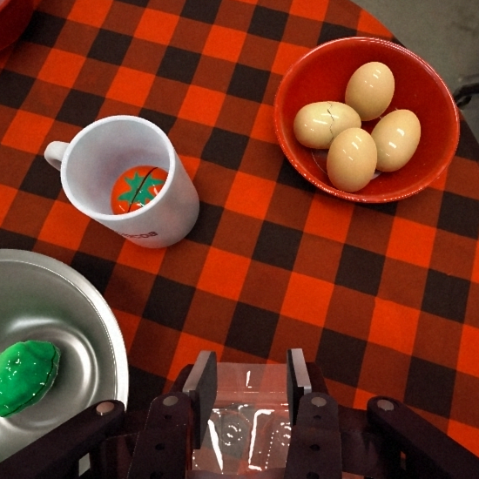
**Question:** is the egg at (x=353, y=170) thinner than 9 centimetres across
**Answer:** Yes

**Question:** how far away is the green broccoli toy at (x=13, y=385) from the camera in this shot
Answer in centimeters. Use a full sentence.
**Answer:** In this image, the depth of the green broccoli toy at (x=13, y=385) is roughly 25.5 centimetres.

